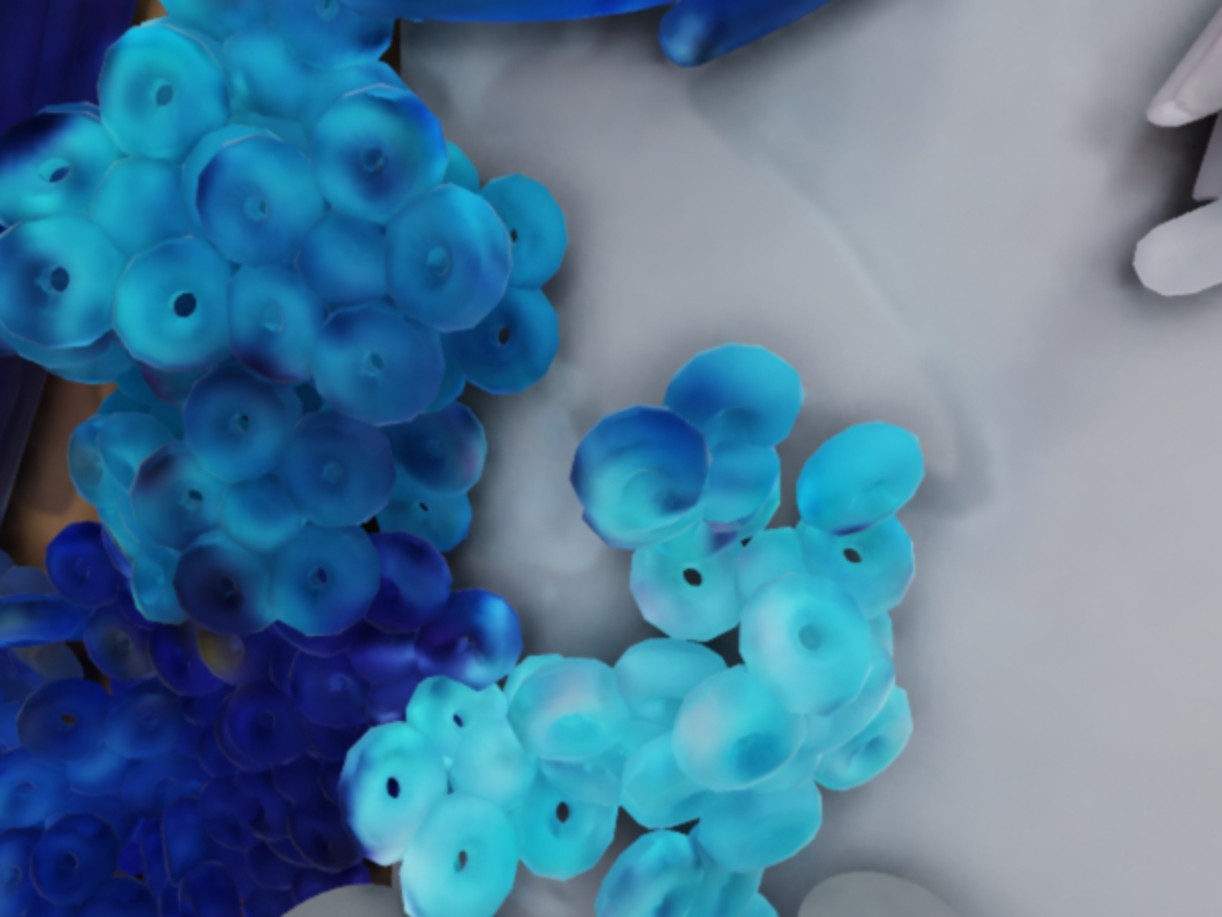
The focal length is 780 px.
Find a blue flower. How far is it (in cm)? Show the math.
Position in the image: (105, 228)
Edges: (88, 344), (160, 23)
Size in the image = sqrt((160 - 88)^2 + (344 - 23)^2) = 329 px
Actual size ≈ 3.6 cm
Distance = focal length * actual size / size in the image = 780 * 3.6 / 329 = 8.5 cm
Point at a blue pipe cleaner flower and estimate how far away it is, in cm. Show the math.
Position in the image: (339, 222)
Edges: (311, 143), (418, 413)
Size in the image = sqrt((418 - 311)^2 + (413 - 143)^2) = 290 px
Actual size ≈ 3.1 cm
Distance = focal length * actual size / size in the image = 780 * 3.1 / 290 = 8.3 cm
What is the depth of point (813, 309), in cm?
9.1
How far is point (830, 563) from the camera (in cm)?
8.6
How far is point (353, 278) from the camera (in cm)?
8.3
